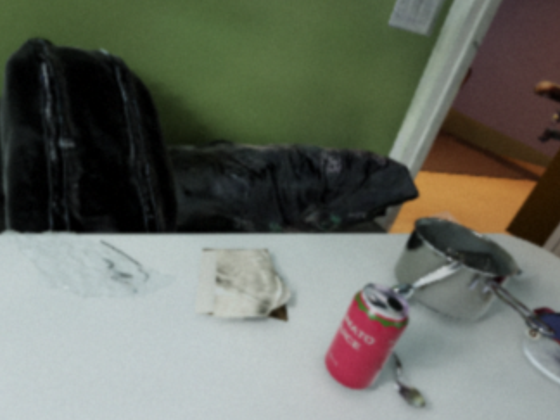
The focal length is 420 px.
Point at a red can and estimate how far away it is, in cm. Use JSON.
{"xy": [386, 313], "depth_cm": 45.2}
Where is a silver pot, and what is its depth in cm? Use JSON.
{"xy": [424, 242], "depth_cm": 68.0}
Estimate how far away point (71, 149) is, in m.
0.776
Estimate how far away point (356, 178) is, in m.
1.328
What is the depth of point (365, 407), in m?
0.491
